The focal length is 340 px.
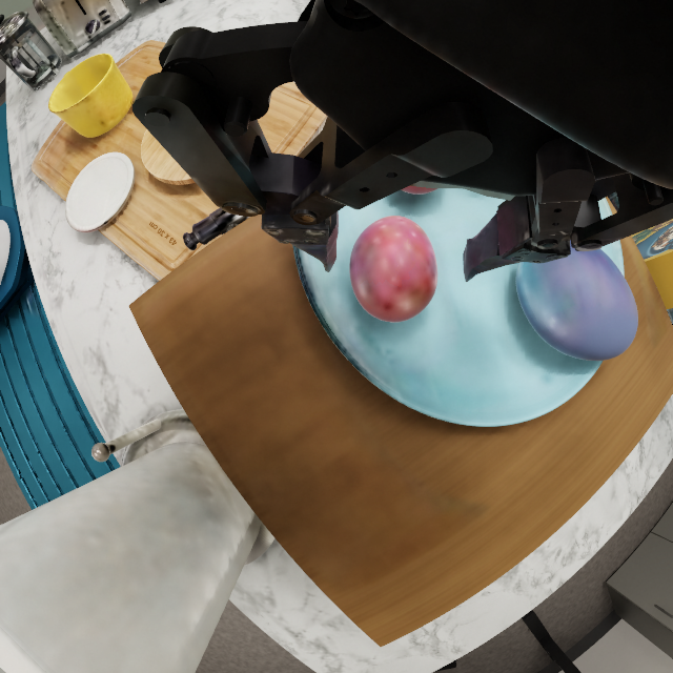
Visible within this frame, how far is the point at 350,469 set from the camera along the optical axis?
205mm

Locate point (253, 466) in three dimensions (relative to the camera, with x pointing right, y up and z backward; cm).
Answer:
(-5.3, -8.4, -20.4)

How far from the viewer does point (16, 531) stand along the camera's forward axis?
0.090 meters

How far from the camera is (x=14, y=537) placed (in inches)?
3.31

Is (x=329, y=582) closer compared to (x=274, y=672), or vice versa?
(x=329, y=582)

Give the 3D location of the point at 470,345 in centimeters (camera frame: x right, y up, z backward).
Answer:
(8.7, -0.6, -20.9)

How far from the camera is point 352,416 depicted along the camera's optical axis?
0.208 meters

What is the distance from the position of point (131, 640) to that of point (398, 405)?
0.644ft

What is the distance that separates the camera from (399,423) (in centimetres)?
20.8

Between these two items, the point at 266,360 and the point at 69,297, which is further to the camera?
the point at 69,297

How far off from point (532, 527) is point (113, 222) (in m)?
0.528

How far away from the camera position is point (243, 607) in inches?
12.47

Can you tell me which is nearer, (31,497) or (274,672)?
(31,497)

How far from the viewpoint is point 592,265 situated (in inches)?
6.29

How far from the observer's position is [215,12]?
38.9cm

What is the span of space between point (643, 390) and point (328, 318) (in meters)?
0.285

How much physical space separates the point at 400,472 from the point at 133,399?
0.304 m
